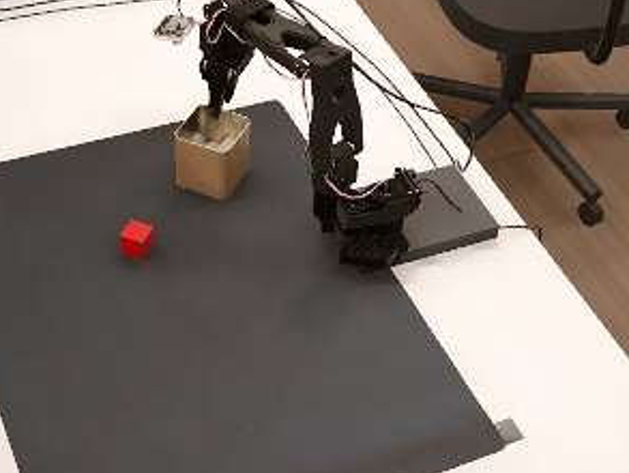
**Question:** distance camera the brown box at x=198, y=168
A. 5.2 ft
B. 18.0 ft
C. 9.6 ft
D. 2.8 ft
**Answer:** A

**Question:** From this vantage point, how far off is the surface at x=172, y=265?
A. 3.2 ft
B. 4.9 ft
**Answer:** B

**Question:** Give me the depth of the red cube at x=142, y=241.
A. 6.9 ft
B. 4.9 ft
**Answer:** B

**Question:** I need to know if the surface at x=314, y=314 is closer than 3 ft to the camera.
A. Yes
B. No
**Answer:** B

**Question:** how far away is the surface at x=290, y=385 from the camera in this shot
A. 4.6 ft
B. 33.5 ft
C. 17.2 ft
D. 8.9 ft
**Answer:** A

**Question:** What distance separates the surface at x=447, y=446 from the camera?
A. 4.4 ft
B. 8.8 ft
C. 2.2 ft
**Answer:** A

**Question:** Please compute the straight-line distance between the surface at x=314, y=364 and the brown box at x=198, y=168.
A. 0.3 ft
B. 1.0 ft
C. 0.1 ft
D. 0.5 ft
**Answer:** B

